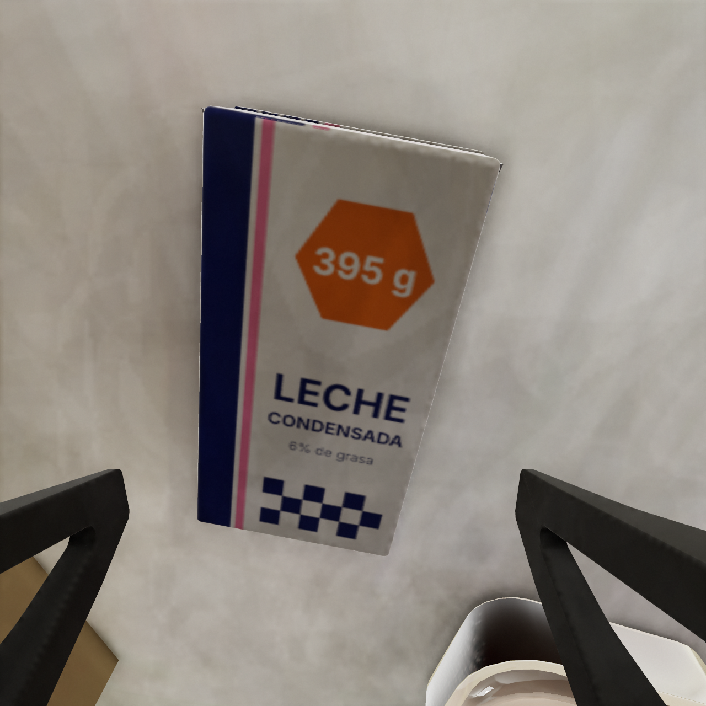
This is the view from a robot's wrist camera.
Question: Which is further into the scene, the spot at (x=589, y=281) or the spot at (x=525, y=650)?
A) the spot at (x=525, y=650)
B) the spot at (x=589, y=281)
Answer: A

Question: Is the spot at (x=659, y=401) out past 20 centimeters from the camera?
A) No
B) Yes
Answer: A

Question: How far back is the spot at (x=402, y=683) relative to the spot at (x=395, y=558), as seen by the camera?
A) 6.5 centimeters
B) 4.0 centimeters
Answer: B

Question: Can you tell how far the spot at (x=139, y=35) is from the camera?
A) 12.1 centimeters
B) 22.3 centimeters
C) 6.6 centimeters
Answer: A

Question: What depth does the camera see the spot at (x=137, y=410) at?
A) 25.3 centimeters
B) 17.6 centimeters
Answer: B

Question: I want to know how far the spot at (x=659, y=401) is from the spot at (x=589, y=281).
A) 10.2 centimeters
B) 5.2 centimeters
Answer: B

